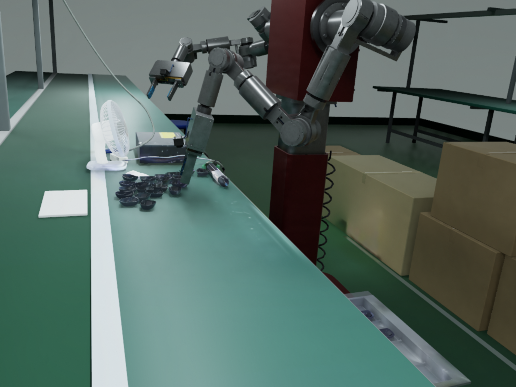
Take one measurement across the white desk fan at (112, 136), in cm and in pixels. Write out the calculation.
Physical size ≈ 10.4 cm
Opposite edges: (92, 134), (128, 138)
Size in the image = √((128 - 92)² + (138 - 134)²) = 36 px
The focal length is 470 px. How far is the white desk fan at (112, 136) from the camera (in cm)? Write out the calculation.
Depth = focal length · physical size / size in the image = 470 · 10.4 / 36 = 135.8 cm
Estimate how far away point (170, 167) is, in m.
1.534
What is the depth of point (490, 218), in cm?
203.9
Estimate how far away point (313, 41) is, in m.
1.245
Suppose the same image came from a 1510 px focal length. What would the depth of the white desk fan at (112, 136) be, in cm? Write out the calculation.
Depth = focal length · physical size / size in the image = 1510 · 10.4 / 36 = 436.2 cm
